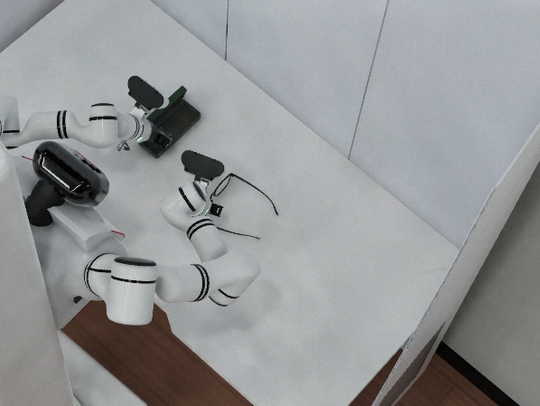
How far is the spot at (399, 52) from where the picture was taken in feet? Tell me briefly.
From the lens, the spot at (399, 52) is about 8.1 feet away.
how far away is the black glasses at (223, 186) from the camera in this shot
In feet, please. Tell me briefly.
The z-distance from the camera to the black glasses at (223, 186) is 9.4 feet.
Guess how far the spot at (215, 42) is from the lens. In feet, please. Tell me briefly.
From the lens, the spot at (215, 42) is about 9.9 feet away.
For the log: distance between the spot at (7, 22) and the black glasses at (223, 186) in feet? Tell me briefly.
The straight-line distance between the spot at (7, 22) and the black glasses at (223, 186) is 2.2 feet.
